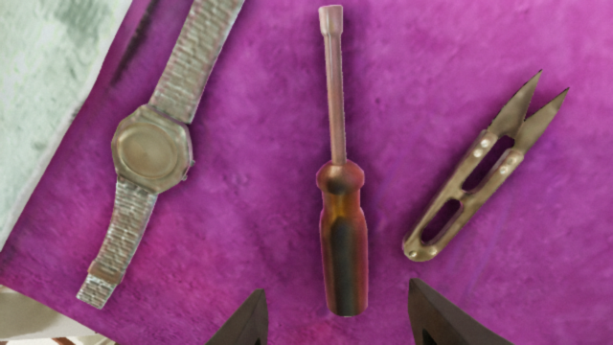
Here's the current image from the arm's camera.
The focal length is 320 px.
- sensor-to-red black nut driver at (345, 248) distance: 5.3 inches.
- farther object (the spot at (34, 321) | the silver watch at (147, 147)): The spot at (34, 321).
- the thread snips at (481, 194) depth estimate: 5.6 inches.
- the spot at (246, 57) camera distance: 5.0 inches.
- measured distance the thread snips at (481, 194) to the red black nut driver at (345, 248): 2.6 inches.
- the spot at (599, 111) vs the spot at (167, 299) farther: The spot at (167, 299).
